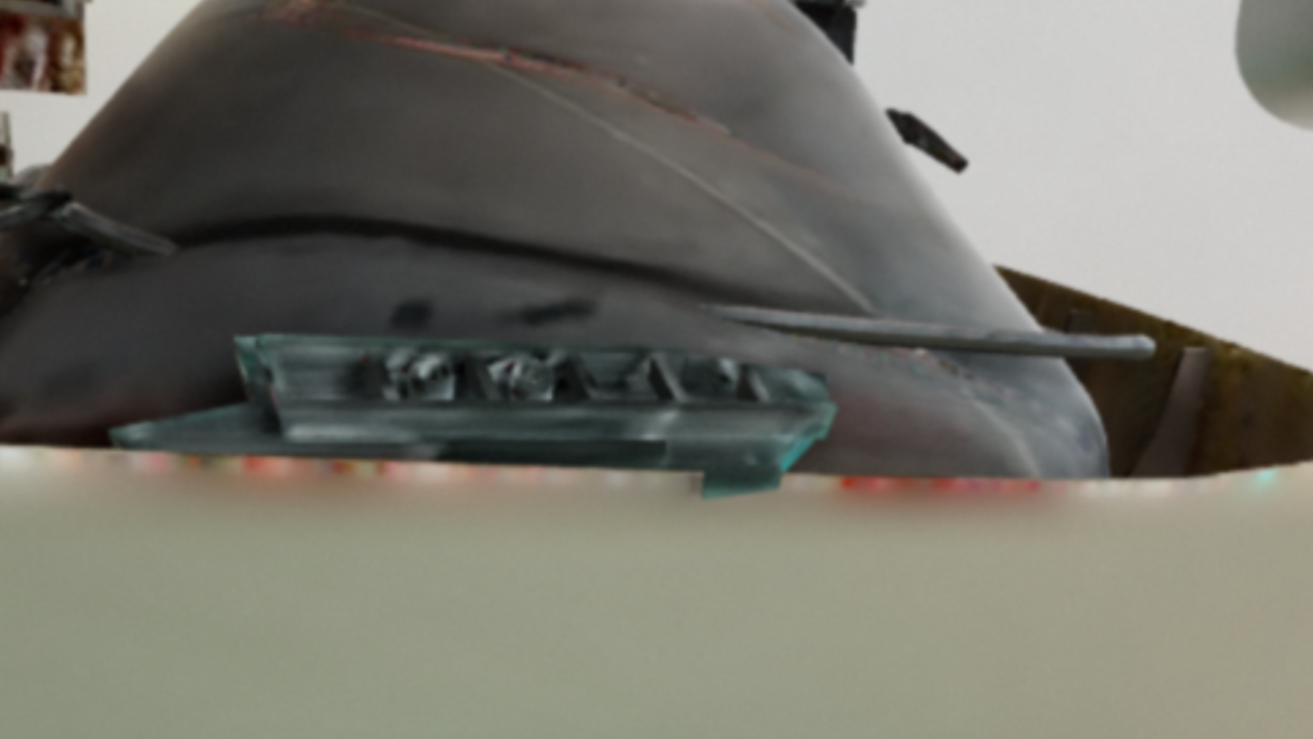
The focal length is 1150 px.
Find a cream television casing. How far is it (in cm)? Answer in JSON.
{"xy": [1132, 509], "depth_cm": 24.7}
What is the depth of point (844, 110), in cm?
34.3
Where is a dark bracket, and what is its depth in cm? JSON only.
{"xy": [558, 408], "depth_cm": 21.5}
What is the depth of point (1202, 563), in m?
0.26
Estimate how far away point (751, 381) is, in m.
0.23
